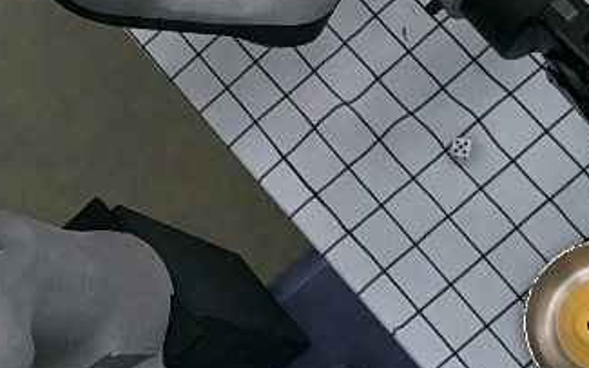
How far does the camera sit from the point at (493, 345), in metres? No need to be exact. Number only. 1.15
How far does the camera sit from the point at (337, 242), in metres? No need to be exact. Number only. 1.21
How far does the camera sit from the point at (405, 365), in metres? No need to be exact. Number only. 1.53
